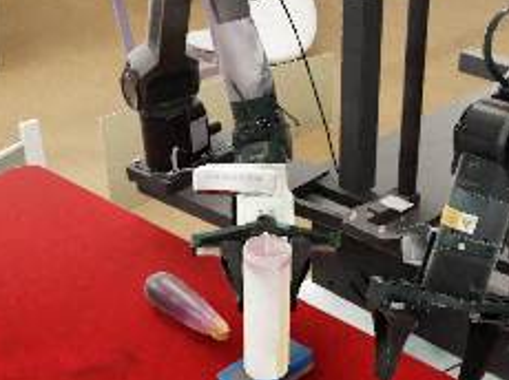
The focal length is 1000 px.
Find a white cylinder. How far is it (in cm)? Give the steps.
Position in the image: (271, 292)
Endpoints: (243, 305), (289, 305)
Apparent size = 289 - 243 = 46 px
Physical size ~ 4.8 cm
Depth = focal length * physical size / apparent size = 1000 * 4.8 / 46 = 104.3 cm
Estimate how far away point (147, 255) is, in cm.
138.0
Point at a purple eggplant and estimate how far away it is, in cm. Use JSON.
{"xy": [162, 294], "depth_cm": 123.9}
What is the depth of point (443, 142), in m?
1.613
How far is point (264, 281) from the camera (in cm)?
102.8
